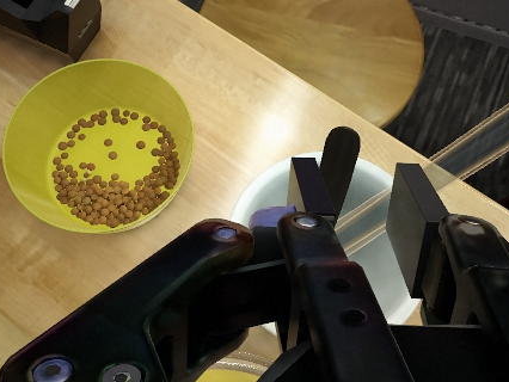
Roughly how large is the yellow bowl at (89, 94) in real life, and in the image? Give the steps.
Real size ~ 12.1 cm
Edges: (2, 146), (194, 146)
Apparent size = 194 - 2 = 192 px
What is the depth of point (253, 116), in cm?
42.8
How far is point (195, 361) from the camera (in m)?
0.117
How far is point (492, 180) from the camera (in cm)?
146.3
